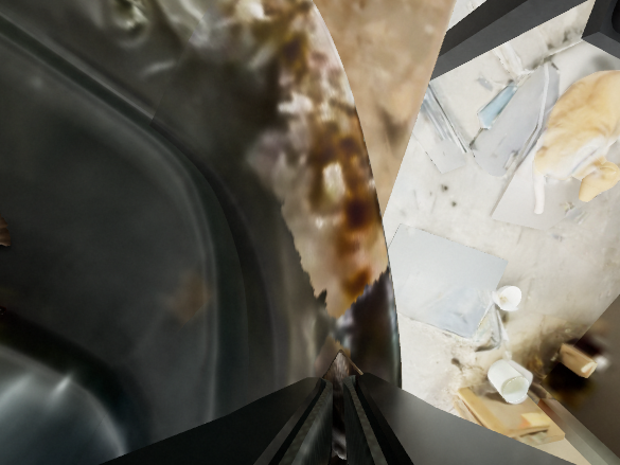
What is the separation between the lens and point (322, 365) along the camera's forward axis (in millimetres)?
70

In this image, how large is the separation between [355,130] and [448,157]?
3.574 ft

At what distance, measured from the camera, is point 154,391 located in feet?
0.428

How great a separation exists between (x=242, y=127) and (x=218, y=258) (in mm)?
52

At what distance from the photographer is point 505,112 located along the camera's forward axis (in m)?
0.937

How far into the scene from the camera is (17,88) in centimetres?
9.4

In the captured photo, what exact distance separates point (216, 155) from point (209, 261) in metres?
0.045

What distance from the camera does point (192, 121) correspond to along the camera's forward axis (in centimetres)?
8.4

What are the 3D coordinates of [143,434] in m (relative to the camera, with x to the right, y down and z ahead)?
(-0.067, 0.083, 0.131)

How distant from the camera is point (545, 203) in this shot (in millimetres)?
1048

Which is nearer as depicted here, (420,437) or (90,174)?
(420,437)

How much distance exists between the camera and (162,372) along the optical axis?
0.421ft

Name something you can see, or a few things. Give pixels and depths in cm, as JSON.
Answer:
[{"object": "white tub", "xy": [509, 389], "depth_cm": 129.5}, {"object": "grey floor mat", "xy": [448, 300], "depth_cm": 118.1}, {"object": "light blue scrap", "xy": [494, 106], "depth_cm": 92.1}]

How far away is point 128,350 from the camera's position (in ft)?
0.434

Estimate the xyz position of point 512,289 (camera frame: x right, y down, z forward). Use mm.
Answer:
(982, 265, 1170)

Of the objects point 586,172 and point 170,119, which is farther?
point 586,172

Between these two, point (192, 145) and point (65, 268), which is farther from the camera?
point (65, 268)

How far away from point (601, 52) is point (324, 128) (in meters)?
1.611
